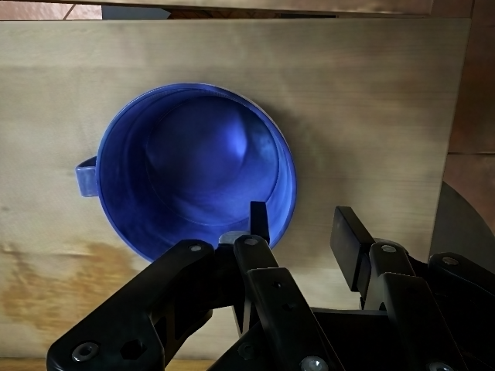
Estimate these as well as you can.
Determine whether the gripper is lined up with pixel 416,86 to a tolerance of 0.05 meters.
A. No B. Yes
A
Along the approach direction, how far is pixel 416,86 past the fingertips?
A. 0.115 meters B. 0.063 meters
B
How far away from the fingertips is pixel 8,39?
A. 0.043 meters B. 0.210 meters C. 0.462 meters D. 0.096 meters
B
the move, not forward, that aims the claw at pixel 1,362?
A. 0.228 meters to the left, 0.168 meters down B. 0.228 meters to the left, 0.168 meters up C. 0.228 meters to the right, 0.168 meters down D. 0.228 meters to the right, 0.168 meters up
A
How far forward must the end effector still travel before its fingertips draw level with pixel 1,362?
A. 0.142 meters B. 0.078 meters
B
